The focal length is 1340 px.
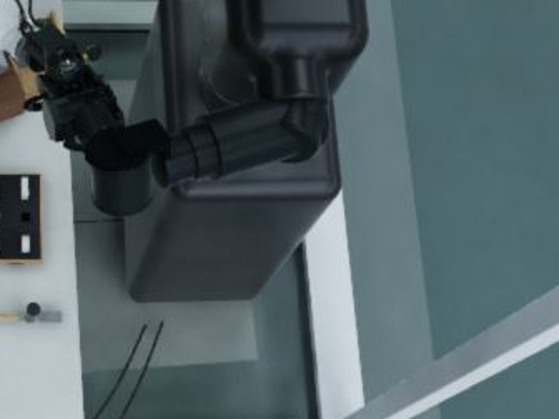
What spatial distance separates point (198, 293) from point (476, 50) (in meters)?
1.025

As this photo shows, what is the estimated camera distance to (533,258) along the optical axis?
128.65 inches

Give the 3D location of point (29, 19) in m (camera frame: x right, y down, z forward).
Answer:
(-0.372, -0.284, 1.980)

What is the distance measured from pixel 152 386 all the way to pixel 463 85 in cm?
109.4

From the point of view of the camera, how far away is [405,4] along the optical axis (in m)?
3.409

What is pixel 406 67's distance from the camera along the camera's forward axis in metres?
3.355

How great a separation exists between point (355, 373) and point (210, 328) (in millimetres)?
338

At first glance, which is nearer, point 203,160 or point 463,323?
point 203,160

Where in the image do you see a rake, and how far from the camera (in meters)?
(55,316), 2.108 meters

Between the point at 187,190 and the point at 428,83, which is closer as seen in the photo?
the point at 187,190

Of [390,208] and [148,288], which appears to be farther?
[390,208]

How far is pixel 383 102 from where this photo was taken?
331.3 centimetres

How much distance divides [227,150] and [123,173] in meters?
0.147

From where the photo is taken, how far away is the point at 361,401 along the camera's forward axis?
2987mm

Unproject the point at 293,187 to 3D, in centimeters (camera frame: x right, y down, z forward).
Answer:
(2.4, -3.8, 228.0)

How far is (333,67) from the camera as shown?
186.6cm

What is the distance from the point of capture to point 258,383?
119.43 inches

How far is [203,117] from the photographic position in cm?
177.9
